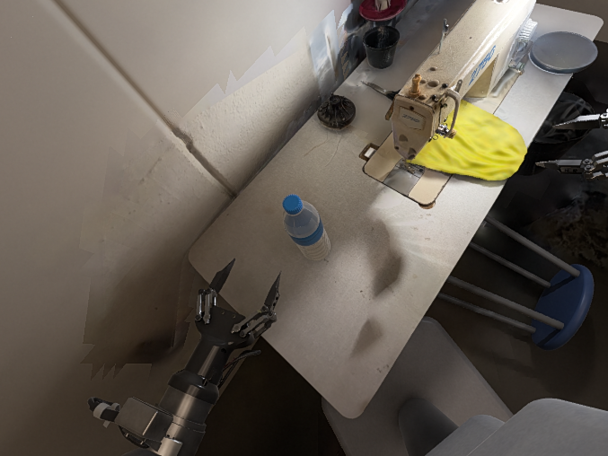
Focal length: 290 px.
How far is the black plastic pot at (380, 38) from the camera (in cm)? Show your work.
True size: about 12.2 cm
Edge pixels: (381, 25), (381, 69)
Size in pixels = 69 - 25 = 44 px
Depth = focal length * true size / size in pixels = 290 * 12.2 / 44 = 80.4 cm
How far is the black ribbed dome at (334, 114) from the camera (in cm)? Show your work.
True size: about 10.2 cm
Edge pixels: (325, 126), (348, 99)
Size in pixels = sqrt((348 - 325)^2 + (126 - 99)^2) = 35 px
Depth = focal length * true size / size in pixels = 290 * 10.2 / 35 = 84.5 cm
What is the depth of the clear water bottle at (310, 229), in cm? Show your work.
True size: about 5.9 cm
Edge pixels: (292, 239), (322, 224)
Size in pixels = sqrt((322 - 292)^2 + (239 - 224)^2) = 34 px
Depth = focal length * true size / size in pixels = 290 * 5.9 / 34 = 50.3 cm
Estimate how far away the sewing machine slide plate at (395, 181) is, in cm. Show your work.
True size: about 6.2 cm
Edge pixels: (389, 174), (412, 187)
Size in pixels = sqrt((412 - 389)^2 + (187 - 174)^2) = 26 px
Depth = focal length * true size / size in pixels = 290 * 6.2 / 26 = 69.2 cm
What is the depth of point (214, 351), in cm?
40.0
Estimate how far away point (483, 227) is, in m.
1.376
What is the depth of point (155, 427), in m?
0.304
